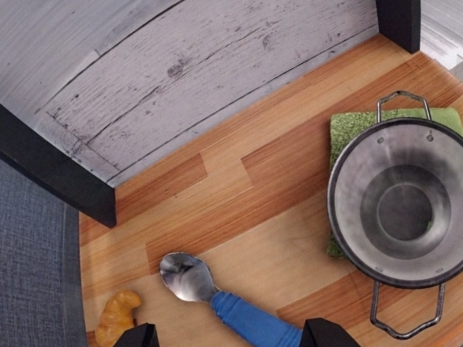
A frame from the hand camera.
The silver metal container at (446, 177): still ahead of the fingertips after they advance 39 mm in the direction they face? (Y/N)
Y
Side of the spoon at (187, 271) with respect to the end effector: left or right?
left
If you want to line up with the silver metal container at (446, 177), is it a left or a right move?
right
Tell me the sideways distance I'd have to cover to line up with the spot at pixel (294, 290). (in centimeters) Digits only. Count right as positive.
4.2
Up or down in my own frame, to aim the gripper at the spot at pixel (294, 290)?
down
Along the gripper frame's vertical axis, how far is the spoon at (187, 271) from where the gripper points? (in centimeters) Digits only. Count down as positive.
3.3
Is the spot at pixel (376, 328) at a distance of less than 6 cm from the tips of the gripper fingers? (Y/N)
N
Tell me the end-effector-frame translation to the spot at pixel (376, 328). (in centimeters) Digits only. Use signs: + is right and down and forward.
8.5, 3.5, 2.8
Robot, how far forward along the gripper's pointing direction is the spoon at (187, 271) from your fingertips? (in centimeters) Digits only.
10.1
